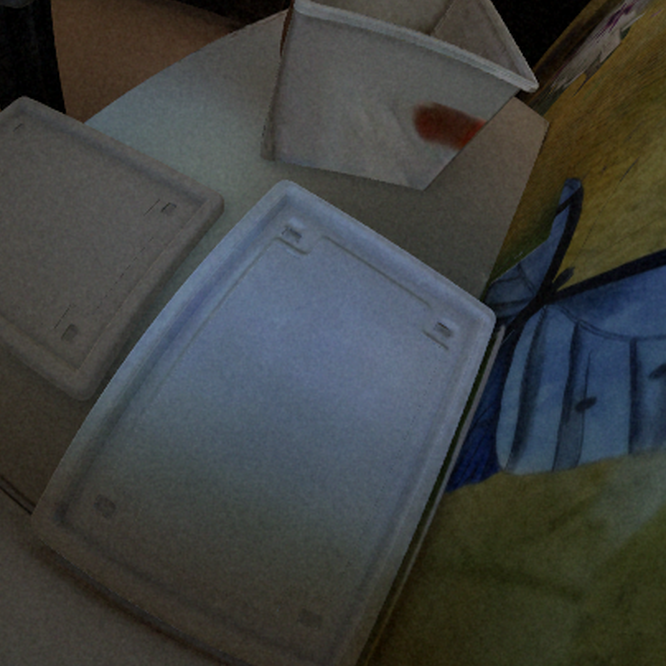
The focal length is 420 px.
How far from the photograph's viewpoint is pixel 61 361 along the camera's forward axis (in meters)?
0.41

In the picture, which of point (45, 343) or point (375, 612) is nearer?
point (375, 612)

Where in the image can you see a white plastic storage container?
(389, 127)

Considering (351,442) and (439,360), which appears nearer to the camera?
(351,442)

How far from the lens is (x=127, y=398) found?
35.1 cm

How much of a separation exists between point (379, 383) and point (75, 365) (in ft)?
1.11

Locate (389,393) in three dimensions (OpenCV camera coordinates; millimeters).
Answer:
(57, 61, 421)

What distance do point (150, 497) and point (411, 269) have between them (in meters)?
0.36

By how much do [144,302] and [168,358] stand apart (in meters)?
0.12

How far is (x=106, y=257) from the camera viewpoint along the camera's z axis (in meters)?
0.47

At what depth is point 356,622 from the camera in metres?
0.31

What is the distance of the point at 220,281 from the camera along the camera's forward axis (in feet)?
1.39

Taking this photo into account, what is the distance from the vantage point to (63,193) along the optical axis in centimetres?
48.3

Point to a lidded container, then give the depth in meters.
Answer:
(104, 218), 0.490 meters

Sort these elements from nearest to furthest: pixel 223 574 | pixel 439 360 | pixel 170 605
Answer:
pixel 170 605
pixel 223 574
pixel 439 360

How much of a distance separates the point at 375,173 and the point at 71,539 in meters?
0.62

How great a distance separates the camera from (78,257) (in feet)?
1.51

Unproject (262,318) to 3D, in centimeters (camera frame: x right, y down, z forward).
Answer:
(-7.0, -1.4, 41.8)

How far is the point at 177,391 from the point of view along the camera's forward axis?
1.212ft
